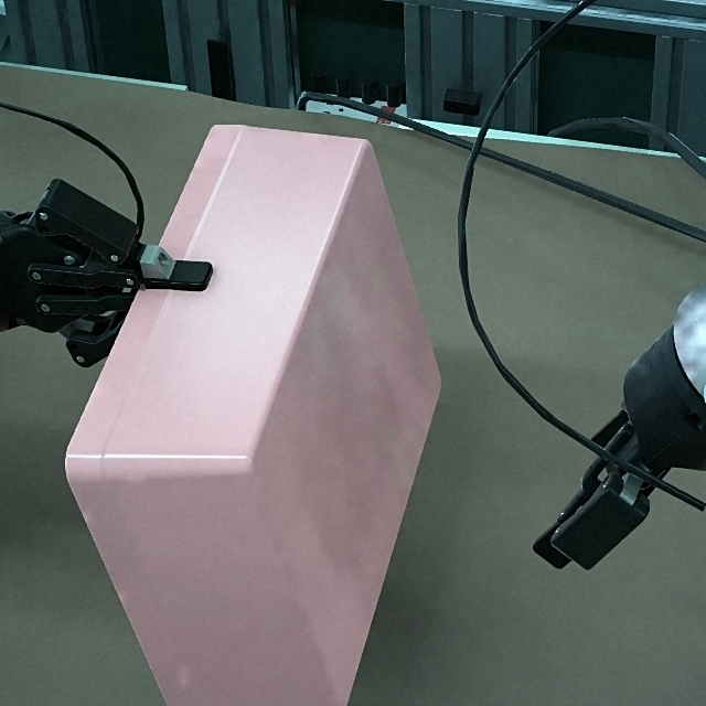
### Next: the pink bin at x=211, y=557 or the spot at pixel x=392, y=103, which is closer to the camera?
the pink bin at x=211, y=557

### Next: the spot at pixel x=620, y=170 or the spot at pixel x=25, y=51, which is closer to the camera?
the spot at pixel x=620, y=170

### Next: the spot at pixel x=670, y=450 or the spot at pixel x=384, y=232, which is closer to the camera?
the spot at pixel x=670, y=450

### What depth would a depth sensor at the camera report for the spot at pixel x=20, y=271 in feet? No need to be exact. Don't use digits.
five feet

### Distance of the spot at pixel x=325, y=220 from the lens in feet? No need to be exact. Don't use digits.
five feet

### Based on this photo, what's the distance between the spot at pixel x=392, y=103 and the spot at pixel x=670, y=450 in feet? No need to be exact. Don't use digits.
three feet

